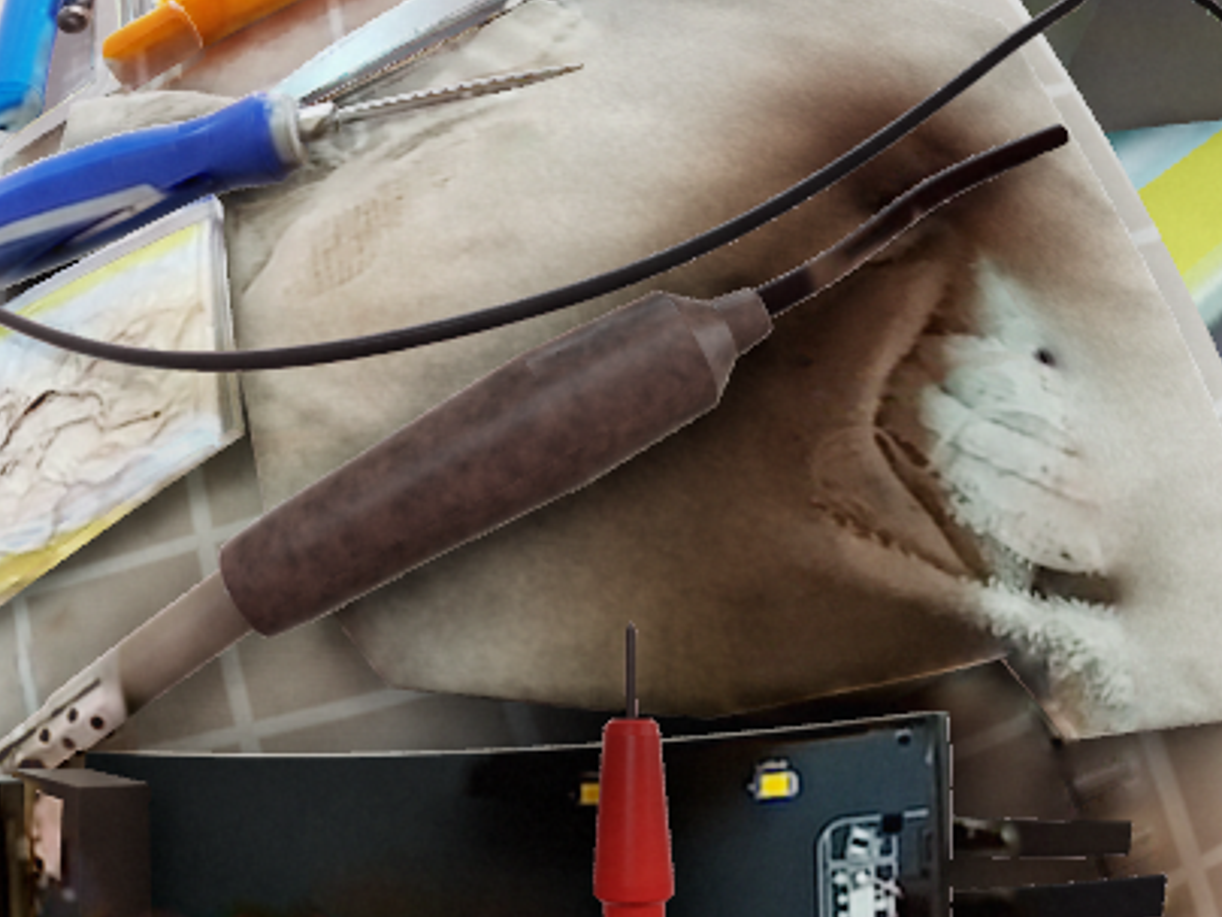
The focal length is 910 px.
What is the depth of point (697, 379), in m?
0.13
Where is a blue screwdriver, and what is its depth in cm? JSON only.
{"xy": [19, 210], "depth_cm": 13.9}
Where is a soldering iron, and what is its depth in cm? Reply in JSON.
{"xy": [515, 437], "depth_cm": 12.4}
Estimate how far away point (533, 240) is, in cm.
15.1
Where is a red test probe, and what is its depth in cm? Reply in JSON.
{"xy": [624, 827], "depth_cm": 10.7}
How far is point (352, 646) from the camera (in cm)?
14.0
